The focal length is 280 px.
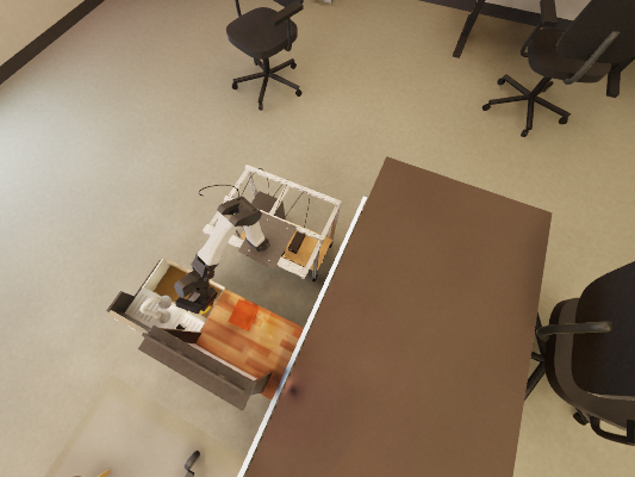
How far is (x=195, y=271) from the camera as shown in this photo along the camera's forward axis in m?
0.978

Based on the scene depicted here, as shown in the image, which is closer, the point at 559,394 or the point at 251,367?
the point at 251,367

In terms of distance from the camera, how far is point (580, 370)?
3.719ft

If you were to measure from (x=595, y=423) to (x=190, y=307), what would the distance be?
165.0 cm

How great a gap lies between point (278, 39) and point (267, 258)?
175.7 centimetres

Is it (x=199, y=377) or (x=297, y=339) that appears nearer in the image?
(x=199, y=377)

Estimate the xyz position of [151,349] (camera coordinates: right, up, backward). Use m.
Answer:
(-0.503, -0.329, -0.780)

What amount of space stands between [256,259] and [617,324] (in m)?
1.320

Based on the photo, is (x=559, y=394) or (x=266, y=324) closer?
(x=266, y=324)

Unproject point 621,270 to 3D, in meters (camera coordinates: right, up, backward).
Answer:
(1.075, -0.116, -1.127)

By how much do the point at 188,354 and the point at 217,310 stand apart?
41.9cm

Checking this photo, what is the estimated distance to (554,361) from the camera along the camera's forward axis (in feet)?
4.177

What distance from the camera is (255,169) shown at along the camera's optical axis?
144.8 cm

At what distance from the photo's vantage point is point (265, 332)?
1.172 m

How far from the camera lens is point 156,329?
0.802 metres

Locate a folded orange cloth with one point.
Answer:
(242,311)

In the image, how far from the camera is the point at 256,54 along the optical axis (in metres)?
2.013

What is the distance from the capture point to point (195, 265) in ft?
3.107
